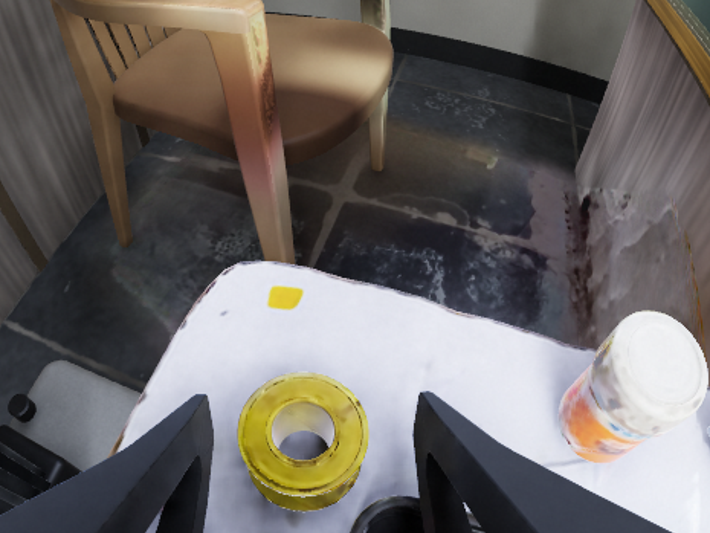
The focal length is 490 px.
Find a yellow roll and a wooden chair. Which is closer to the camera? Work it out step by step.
Yellow roll: at (313, 491), depth ~ 10.3 cm
Wooden chair: at (266, 63), depth ~ 56.2 cm
Compare the depths: 10.3 < 56.2
Closer to the camera: yellow roll
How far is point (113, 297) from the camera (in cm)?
107.6
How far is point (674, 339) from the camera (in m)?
0.100
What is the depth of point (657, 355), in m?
0.098
